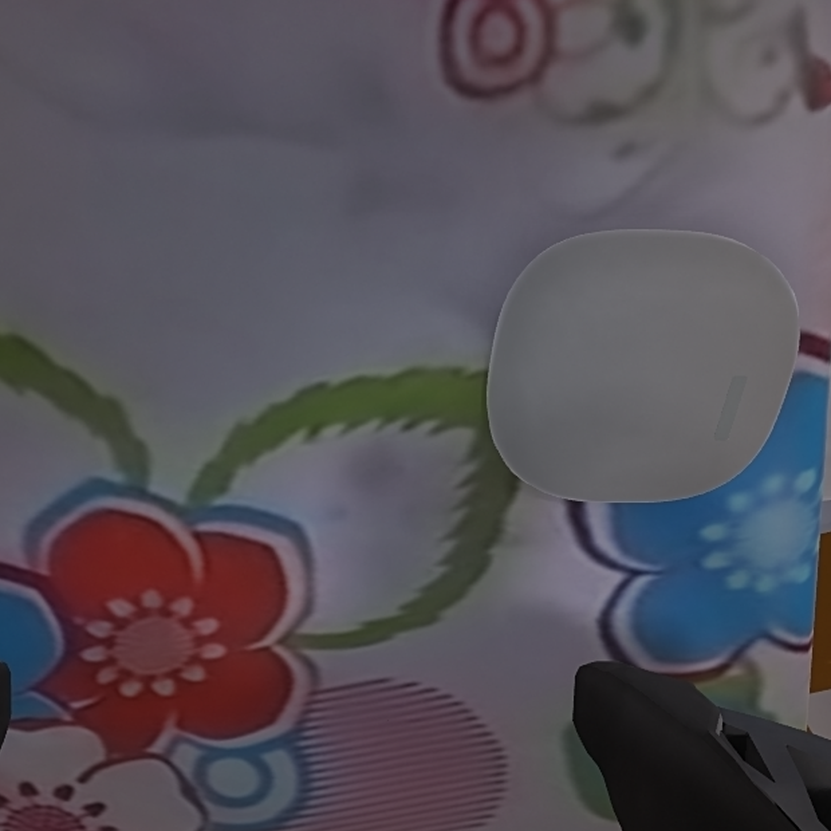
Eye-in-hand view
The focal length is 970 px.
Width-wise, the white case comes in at 4.6 cm.
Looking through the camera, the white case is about 14.3 cm away.
